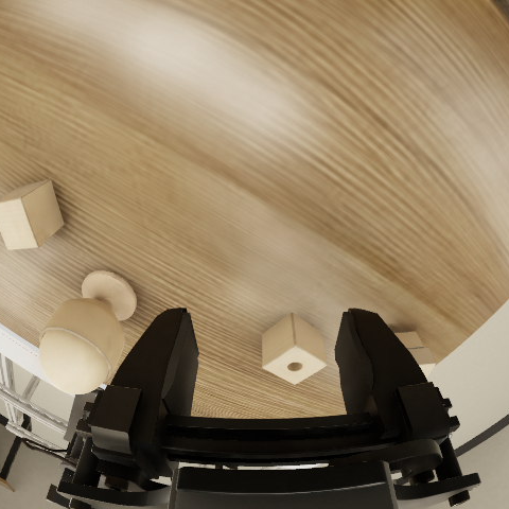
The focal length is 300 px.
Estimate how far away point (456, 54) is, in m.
0.108
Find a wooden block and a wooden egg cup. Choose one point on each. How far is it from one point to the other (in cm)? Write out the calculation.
Wooden block: at (288, 348), depth: about 17.1 cm
Wooden egg cup: at (77, 317), depth: about 13.5 cm
Difference in the image plane: about 11.4 cm
Depth difference = 17.1 - 13.5 = 3.6 cm
Distance = sqrt(difference in the image plane^2 + depth difference^2) = sqrt(11.4^2 + 3.6^2) = 12.0 cm
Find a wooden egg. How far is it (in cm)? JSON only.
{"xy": [72, 352], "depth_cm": 12.3}
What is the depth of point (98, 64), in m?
0.115
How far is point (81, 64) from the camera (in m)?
0.113
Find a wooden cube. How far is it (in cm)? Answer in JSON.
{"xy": [34, 210], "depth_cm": 13.1}
